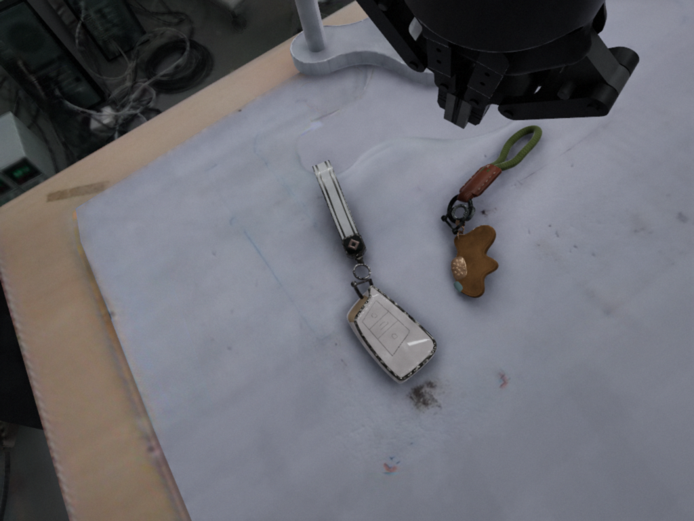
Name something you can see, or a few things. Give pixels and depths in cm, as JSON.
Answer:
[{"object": "white car key fob", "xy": [387, 318], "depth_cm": 35.4}, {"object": "green cord keychain", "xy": [474, 242], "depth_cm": 36.8}]

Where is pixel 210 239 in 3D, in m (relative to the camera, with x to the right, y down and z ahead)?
(-0.121, -0.019, 0.433)

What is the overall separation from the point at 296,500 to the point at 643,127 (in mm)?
399

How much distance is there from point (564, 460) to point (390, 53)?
15.04 inches

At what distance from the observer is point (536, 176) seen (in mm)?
407

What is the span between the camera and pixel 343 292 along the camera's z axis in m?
0.387

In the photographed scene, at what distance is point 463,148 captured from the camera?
0.432m

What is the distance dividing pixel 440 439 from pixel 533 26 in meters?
0.261

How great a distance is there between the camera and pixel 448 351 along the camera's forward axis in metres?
0.352

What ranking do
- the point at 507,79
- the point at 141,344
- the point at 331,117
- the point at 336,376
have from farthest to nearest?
the point at 331,117, the point at 141,344, the point at 336,376, the point at 507,79

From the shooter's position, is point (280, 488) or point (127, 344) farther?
point (127, 344)

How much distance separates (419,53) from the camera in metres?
0.238

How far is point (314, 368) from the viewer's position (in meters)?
0.363

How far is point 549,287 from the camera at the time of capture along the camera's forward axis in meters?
0.361

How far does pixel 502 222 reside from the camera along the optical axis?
15.44 inches

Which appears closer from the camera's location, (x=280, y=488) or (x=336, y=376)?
(x=280, y=488)

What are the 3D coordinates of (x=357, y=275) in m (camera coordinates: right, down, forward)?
(0.008, 0.012, 0.392)

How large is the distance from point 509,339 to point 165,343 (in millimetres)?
265
